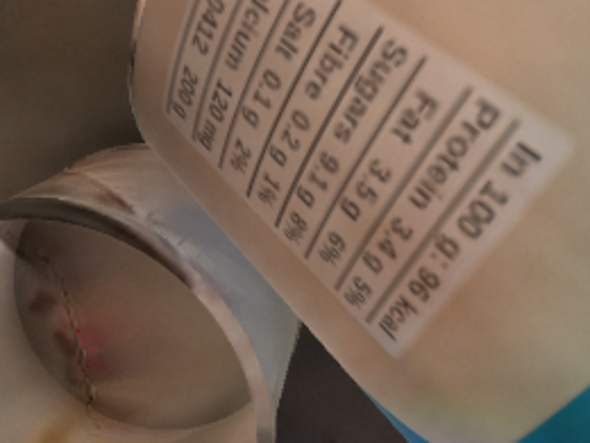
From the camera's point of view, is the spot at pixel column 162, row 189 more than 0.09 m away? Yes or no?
yes
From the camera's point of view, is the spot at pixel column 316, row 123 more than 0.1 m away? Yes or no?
no
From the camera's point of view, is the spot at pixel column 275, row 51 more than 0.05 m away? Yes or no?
yes
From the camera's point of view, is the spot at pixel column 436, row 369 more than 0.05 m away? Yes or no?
yes
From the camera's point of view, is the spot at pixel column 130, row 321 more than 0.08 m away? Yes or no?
yes
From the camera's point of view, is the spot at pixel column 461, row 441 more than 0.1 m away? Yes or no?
no
